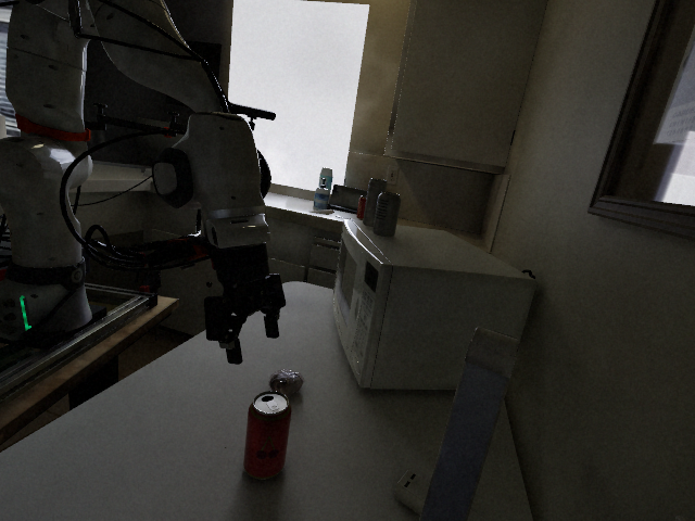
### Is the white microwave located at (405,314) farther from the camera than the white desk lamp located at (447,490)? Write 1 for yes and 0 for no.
1

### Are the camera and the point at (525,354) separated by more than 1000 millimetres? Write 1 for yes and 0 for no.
0

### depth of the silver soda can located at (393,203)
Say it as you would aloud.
Nine hundred eighty-eight millimetres

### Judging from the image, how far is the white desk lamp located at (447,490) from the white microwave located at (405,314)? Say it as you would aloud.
Four hundred eighty-seven millimetres

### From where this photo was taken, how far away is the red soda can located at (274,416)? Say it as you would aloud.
Five hundred forty-four millimetres

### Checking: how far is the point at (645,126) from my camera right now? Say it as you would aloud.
Four hundred eighty-nine millimetres

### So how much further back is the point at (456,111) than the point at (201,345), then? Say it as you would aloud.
Eight hundred one millimetres

